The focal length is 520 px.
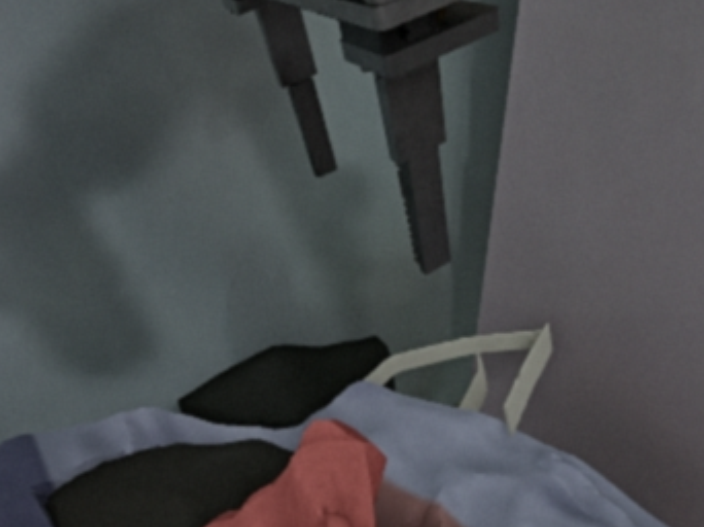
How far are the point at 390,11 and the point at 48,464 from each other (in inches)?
12.11

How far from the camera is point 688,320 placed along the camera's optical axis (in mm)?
332

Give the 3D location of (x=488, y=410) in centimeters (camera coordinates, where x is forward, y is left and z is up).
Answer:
(56.7, -14.1, -14.7)

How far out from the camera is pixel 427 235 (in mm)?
198

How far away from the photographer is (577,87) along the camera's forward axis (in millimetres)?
339

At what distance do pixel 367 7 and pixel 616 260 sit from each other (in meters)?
0.307

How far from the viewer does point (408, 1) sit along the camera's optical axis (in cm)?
11.4

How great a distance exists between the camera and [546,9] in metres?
0.337

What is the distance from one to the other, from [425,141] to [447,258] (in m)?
0.057

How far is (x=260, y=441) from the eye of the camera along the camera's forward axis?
0.368 metres

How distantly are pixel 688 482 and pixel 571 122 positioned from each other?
253 mm

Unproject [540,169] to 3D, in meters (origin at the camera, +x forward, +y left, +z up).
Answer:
(0.391, -0.141, 0.073)

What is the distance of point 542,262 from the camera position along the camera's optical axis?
424 millimetres

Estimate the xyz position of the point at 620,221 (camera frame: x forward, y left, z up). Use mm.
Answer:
(348, -176, 30)

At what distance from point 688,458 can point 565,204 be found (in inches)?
7.16

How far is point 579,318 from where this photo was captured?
410 mm

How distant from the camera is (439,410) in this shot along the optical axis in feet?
1.258
